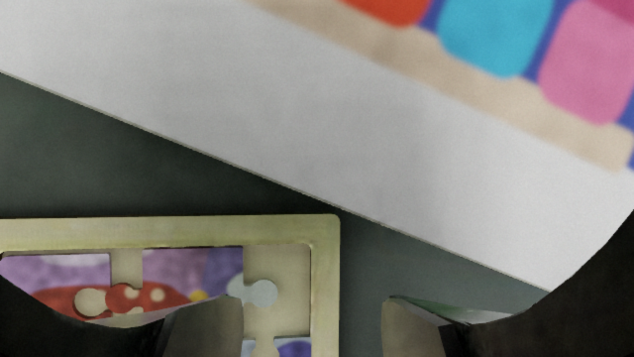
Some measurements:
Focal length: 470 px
Q1. Can you tell if point 346,2 is more than 40 millimeters away from the camera? Reply YES or NO.
A1. YES.

Q2. Point 120,96 from point 276,130, distance?
A2. ~29 millimeters.

Q3. Tell me: point 109,273 or point 276,130, which is nearer the camera?
A3. Point 276,130.

Q4. How far is point 201,263 from me, looking through this camera?
A4. ~143 millimeters.

Q5. the depth at point 120,96?
A5. ~87 millimeters.

